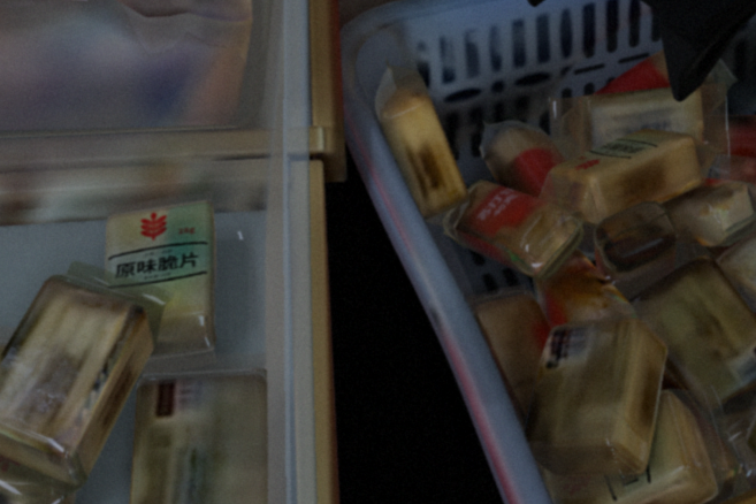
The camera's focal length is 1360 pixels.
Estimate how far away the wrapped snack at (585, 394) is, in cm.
61.0
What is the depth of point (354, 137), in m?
0.677
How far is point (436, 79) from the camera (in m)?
0.763
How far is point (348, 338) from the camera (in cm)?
73.5
